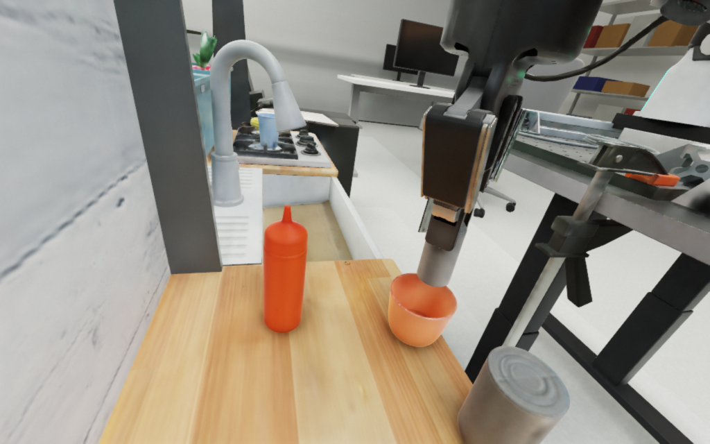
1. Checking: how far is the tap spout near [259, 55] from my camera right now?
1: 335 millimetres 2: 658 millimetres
1: 335 millimetres
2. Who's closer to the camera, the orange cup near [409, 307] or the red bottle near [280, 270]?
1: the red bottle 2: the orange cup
1: the red bottle
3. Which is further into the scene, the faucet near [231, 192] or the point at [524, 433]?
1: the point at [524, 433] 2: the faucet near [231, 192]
2: the faucet near [231, 192]
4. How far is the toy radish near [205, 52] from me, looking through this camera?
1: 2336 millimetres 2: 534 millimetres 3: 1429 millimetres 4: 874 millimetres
2: 534 millimetres
